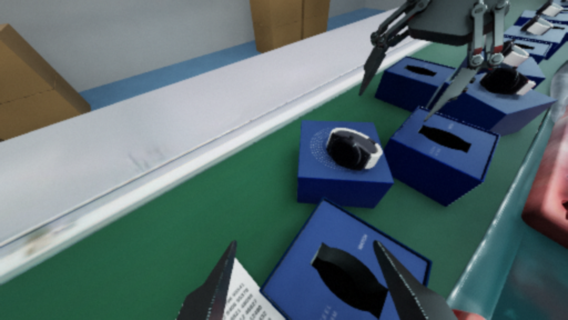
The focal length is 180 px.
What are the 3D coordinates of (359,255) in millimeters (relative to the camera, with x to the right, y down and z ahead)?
(78, 97, 181)

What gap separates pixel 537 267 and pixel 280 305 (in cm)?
34.7

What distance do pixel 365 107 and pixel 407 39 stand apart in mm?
585

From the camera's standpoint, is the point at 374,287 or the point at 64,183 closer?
the point at 374,287

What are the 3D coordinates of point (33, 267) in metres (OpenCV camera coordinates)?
(-0.359, 0.154, 0.253)

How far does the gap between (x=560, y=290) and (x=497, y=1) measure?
1.130 ft

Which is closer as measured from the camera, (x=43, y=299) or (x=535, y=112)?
(x=43, y=299)

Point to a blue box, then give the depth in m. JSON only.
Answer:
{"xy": [417, 146], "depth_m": 0.274}

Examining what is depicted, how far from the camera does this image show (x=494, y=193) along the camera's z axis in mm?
294

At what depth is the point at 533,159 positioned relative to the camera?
13.44 inches

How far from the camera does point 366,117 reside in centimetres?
43.9

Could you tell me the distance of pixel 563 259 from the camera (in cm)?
23.8

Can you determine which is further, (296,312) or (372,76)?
(372,76)

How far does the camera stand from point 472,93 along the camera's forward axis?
0.350 m

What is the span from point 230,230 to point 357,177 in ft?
0.674

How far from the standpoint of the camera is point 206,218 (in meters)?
0.289

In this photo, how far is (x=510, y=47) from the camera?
39.7cm

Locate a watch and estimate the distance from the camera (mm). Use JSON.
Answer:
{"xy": [363, 150], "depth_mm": 216}

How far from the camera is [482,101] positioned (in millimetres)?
333
